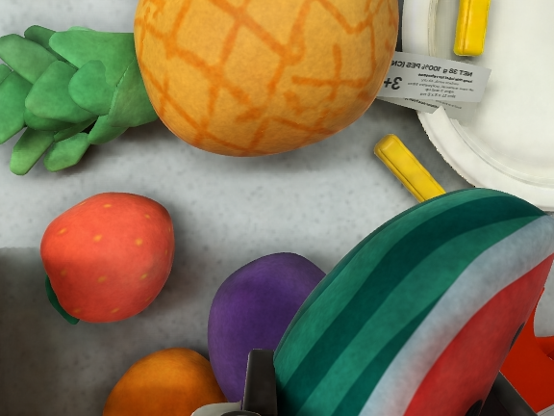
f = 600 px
[INFO] the toy fry at column 471, row 44 depth along approach from fingertips (cm): 13.1
[INFO] gap fingertips the red toy fruit at column 120, row 238 (cm): 11.3
[INFO] the pineapple plushie at column 327, row 51 depth from viewpoint (cm): 19.5
[INFO] required lateral move for the toy fry at column 471, row 44: right
[INFO] left-right and up-down from the gripper axis to the pineapple plushie at column 327, row 51 (cm): 0.8 to the left and 9.3 up
